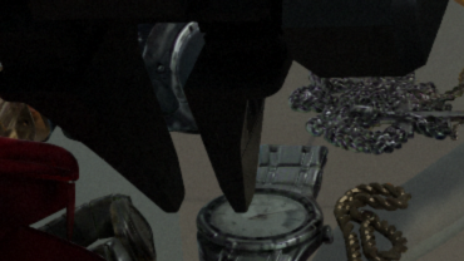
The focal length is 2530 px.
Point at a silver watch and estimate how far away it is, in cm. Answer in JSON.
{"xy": [277, 206], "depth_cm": 90.6}
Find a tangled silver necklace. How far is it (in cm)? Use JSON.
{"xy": [373, 97], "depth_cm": 102.0}
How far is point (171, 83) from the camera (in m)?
0.98
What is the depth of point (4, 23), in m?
0.77
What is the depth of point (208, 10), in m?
0.76
